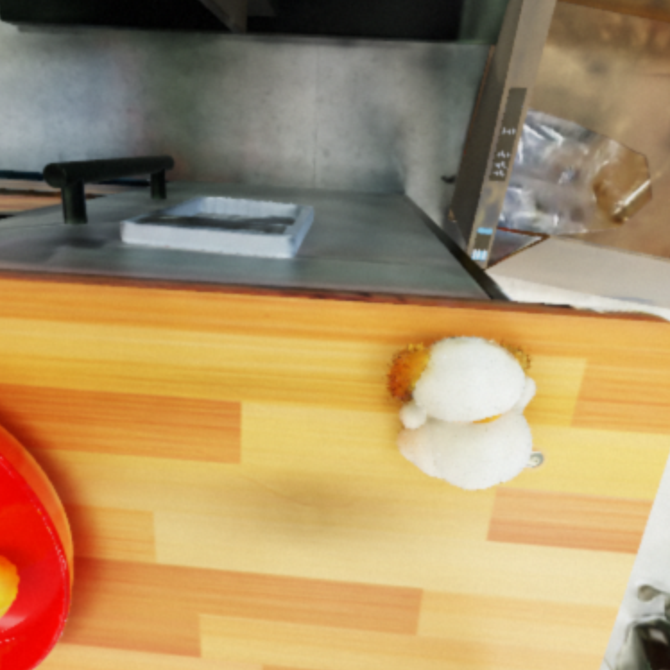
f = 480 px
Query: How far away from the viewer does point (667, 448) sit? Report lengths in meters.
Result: approx. 0.201 m
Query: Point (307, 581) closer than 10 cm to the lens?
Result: nope
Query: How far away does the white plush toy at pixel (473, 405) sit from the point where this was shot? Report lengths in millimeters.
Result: approx. 156 mm
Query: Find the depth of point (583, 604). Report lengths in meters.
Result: approx. 0.234 m
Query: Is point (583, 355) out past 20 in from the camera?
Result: nope
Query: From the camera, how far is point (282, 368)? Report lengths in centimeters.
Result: approx. 19.3 cm
